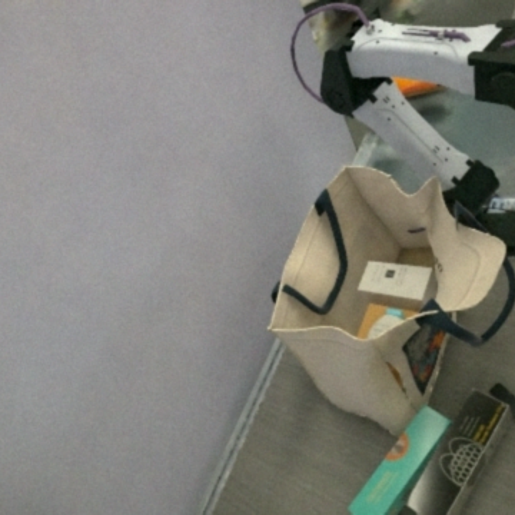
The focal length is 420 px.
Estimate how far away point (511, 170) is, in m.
0.80
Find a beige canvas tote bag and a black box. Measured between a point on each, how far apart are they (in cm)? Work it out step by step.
Beige canvas tote bag: pixel (329, 258), depth ≈ 70.9 cm
Black box: pixel (477, 418), depth ≈ 56.3 cm
Offset in the image plane ≈ 26.7 cm
Depth offset = 70.9 − 56.3 = 14.6 cm
Distance = √(offset in the image plane² + depth offset²) = √(26.7² + 14.6²) = 30.4 cm
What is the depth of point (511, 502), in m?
0.53
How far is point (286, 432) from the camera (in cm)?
74.5
